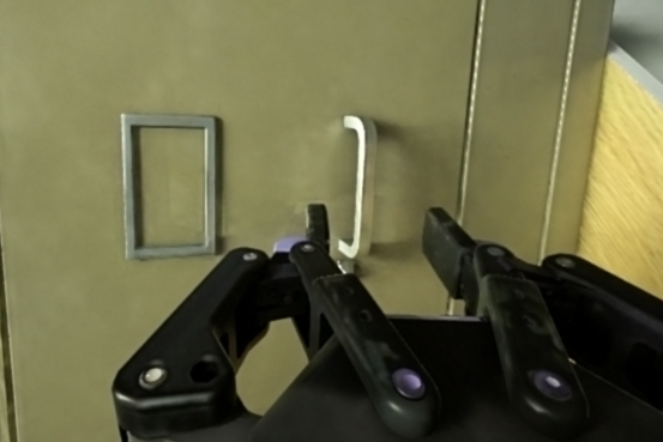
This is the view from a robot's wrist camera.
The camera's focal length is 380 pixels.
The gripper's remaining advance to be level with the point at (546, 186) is 5.6 inches.
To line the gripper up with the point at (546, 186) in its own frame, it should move 6.7 inches to the right and 1.3 inches down.
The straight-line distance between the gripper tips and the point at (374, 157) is 2.8 inches.
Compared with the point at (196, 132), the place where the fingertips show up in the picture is lower.
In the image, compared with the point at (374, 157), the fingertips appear lower.
